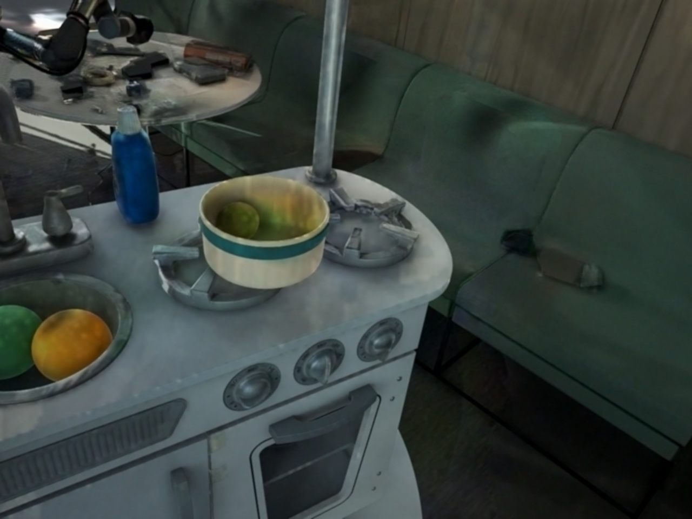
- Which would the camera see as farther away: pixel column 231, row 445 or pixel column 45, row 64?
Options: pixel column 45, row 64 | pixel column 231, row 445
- pixel column 45, row 64
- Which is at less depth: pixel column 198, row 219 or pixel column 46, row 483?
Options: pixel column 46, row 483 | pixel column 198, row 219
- pixel column 46, row 483
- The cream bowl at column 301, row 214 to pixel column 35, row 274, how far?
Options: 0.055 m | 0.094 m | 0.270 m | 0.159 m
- 0.270 m
